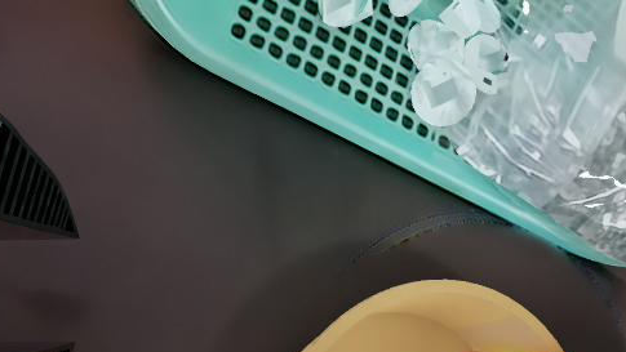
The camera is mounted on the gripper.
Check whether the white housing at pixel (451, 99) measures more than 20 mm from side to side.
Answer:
yes
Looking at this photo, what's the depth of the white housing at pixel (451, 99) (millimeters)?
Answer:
Maybe 370 mm.
